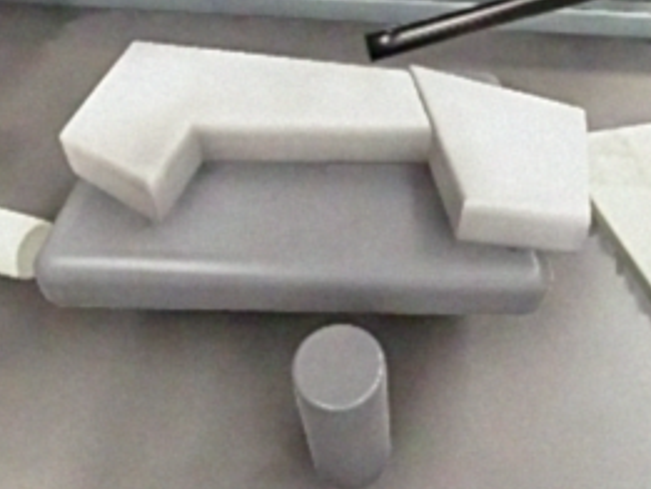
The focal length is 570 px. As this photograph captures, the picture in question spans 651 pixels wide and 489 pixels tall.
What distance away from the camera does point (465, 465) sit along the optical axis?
0.071 metres

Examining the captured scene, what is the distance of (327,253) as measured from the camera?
2.61 inches

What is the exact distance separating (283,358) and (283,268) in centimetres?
2.0

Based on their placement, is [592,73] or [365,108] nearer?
[365,108]

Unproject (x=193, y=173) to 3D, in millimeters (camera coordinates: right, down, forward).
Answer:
(-16, -10, 75)

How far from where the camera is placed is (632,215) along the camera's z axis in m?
0.091

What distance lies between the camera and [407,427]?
7.4 centimetres

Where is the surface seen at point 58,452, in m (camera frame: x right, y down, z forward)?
(-0.029, 0.022, 0.075)

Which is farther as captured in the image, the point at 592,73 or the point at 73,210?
the point at 592,73

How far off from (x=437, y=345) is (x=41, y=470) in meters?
0.049

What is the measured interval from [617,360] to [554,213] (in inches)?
1.21

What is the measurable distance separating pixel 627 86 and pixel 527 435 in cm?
9.1

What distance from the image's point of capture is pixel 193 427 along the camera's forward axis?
7.6cm

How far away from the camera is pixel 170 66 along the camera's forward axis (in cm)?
7.9

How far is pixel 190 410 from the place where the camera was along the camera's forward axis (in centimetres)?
7.7

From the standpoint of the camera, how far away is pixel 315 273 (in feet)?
0.215

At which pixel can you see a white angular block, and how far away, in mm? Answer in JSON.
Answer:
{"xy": [173, 213], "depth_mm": 71}
